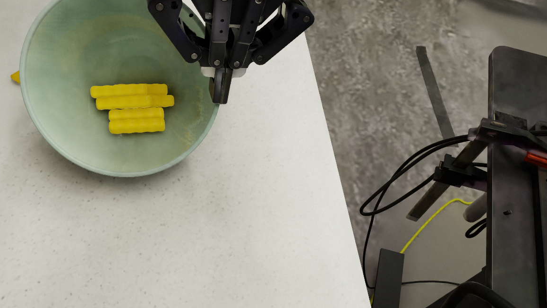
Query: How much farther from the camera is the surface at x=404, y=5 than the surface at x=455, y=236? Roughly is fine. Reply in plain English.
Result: Approximately 0.6 m.
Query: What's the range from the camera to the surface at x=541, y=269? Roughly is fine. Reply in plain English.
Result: It's about 0.5 m away.
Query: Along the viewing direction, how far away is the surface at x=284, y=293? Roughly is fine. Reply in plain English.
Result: The surface at x=284, y=293 sits about 0.4 m away.
